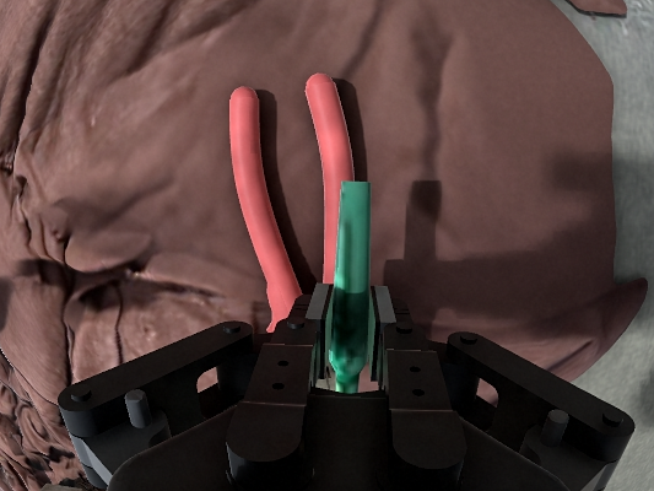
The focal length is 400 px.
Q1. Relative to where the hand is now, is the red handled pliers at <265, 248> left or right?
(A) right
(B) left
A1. B

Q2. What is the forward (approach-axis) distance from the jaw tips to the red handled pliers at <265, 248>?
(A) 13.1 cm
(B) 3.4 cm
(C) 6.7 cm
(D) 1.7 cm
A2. B

